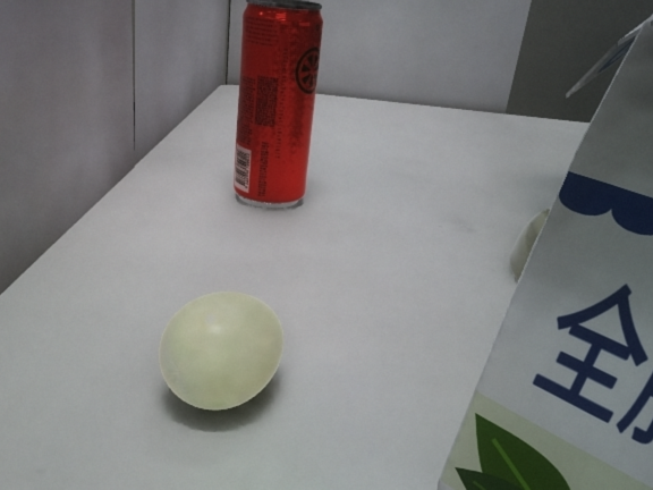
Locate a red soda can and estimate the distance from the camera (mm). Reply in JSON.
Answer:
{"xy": [270, 51], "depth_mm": 431}

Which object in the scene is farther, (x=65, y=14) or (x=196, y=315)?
(x=65, y=14)

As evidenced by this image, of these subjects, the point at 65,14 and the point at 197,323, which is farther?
the point at 65,14

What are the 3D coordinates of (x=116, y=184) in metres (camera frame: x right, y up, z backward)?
(-0.167, 0.048, -0.492)

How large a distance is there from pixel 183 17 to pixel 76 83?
0.274 m

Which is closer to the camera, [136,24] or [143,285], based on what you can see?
[143,285]

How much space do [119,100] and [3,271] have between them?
7.74 inches

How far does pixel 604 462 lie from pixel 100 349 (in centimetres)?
23.7

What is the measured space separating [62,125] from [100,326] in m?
0.143

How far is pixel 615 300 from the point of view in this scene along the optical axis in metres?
0.111

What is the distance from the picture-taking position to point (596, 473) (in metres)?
0.119

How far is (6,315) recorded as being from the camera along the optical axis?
1.017ft

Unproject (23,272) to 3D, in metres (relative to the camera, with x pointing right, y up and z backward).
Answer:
(-0.172, -0.016, -0.350)

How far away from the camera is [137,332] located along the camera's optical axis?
1.018 feet

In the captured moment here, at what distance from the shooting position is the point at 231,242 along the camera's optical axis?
16.52 inches

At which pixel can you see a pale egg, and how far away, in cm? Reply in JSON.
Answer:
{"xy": [223, 357], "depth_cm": 23.9}

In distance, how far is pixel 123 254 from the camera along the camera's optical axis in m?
0.385

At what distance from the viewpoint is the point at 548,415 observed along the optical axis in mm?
121

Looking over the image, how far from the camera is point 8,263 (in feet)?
1.090
